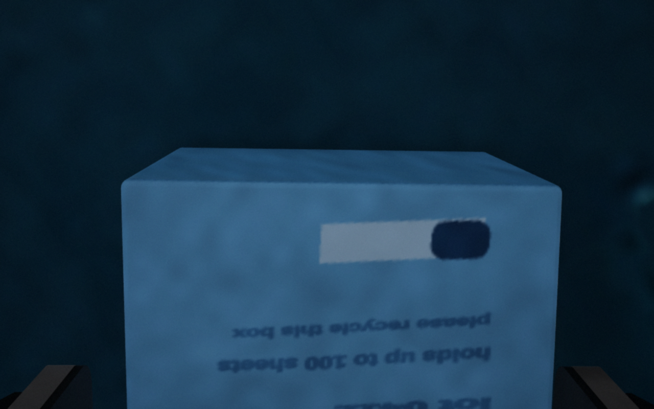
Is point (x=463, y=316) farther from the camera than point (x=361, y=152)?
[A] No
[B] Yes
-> [A] No
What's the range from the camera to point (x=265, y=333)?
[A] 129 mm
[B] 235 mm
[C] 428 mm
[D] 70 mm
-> [A] 129 mm
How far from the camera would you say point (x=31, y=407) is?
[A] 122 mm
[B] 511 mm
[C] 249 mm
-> [A] 122 mm
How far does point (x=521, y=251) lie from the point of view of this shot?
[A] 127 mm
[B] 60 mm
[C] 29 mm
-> [A] 127 mm
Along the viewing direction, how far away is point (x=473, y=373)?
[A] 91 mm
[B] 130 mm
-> [B] 130 mm
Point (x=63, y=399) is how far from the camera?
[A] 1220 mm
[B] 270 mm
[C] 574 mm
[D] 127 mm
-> [D] 127 mm
